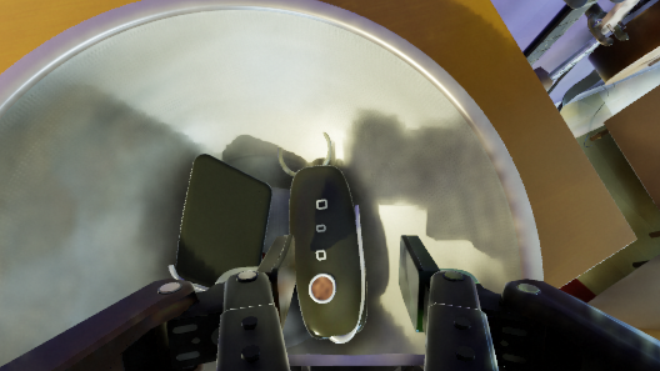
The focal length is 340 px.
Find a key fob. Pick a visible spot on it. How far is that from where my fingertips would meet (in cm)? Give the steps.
Where the fingertips would meet: pixel (346, 256), depth ≈ 14.3 cm
Key fob: pixel (318, 284), depth ≈ 15.7 cm
Forward = object depth − fingertip depth = 15.7 − 14.3 = 1.4 cm
Right of the fingertips ≈ -1.3 cm
Down from the fingertips ≈ 1.4 cm
Total distance = √(forward² + right² + down²) = √(1.4² + (-1.3)² + 1.4²) = 2.4 cm
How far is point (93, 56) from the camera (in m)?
0.121
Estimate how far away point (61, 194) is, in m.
0.134
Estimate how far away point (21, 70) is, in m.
0.108
